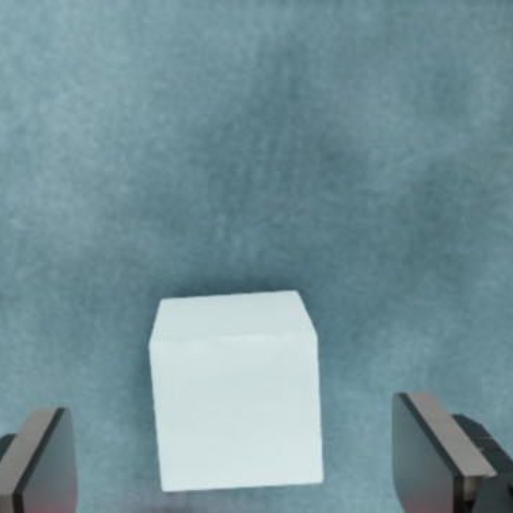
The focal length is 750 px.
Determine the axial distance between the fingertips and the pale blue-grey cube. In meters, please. roughly 0.013 m
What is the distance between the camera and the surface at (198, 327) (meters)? roughly 0.169 m
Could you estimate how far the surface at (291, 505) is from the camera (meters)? roughly 0.207 m
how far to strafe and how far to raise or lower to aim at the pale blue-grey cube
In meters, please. right by 0.008 m and up by 0.002 m
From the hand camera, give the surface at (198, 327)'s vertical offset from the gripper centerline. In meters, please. up by 0.018 m
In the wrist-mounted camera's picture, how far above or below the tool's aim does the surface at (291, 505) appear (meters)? down by 0.042 m
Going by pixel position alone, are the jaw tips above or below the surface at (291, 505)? above
